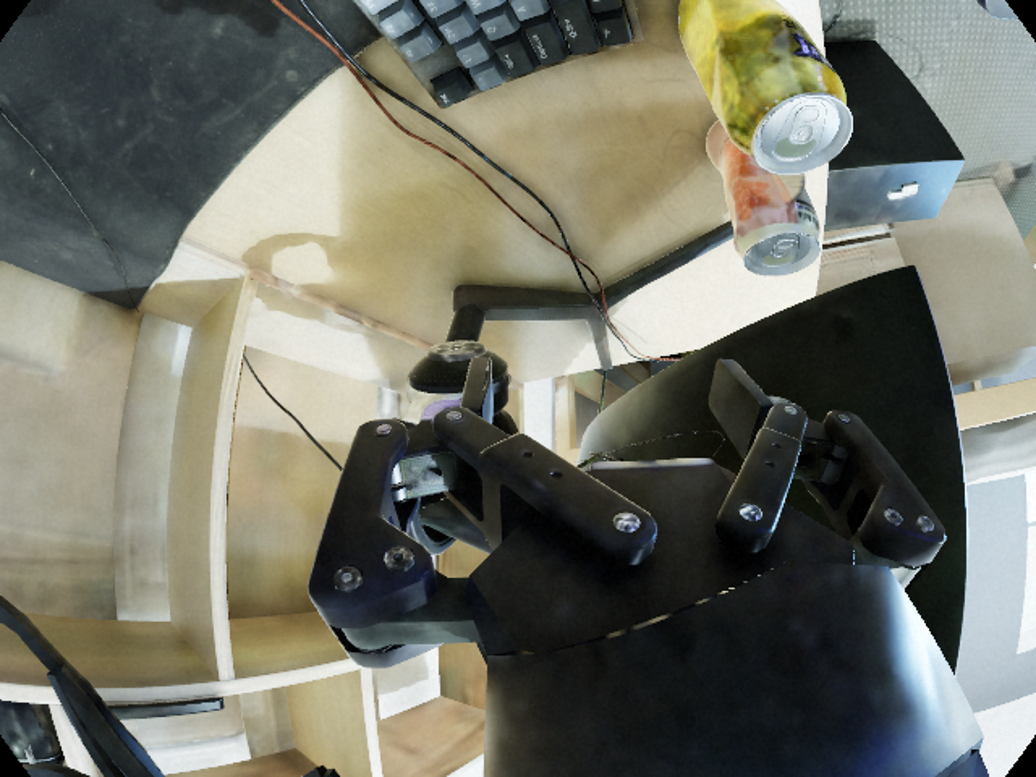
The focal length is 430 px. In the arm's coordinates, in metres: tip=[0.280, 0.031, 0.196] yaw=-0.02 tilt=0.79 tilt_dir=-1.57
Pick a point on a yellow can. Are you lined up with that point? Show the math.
Yellow can: at (758, 80)
Going straight down, the gripper lands at: (564, 70)
Gap right in the picture ≈ 0.069 m
Gap up in the picture ≈ 0.073 m (measured in the arm's xy plane; from this camera angle, the point appears below the landing spot)
Picture right, in the arm's axes = (cos(yaw), sin(yaw)) = (cos(-0.02), sin(-0.02)) = (1.000, -0.020)
Picture up, in the arm's axes = (-sin(yaw), cos(yaw)) = (0.020, 1.000)
Move = gap right × picture right + gap up × picture up = 0.069 × (1.000, -0.020) + 0.073 × (0.020, 1.000) = (0.070, 0.072) m
Goal = tip + move = (0.280, 0.031) + (0.070, 0.072) = (0.350, 0.103) m
Length of the move = √(0.070² + 0.072²) = 0.100 m
Lined up (within 0.02 m)? 0.100 ≥ 0.02, so no
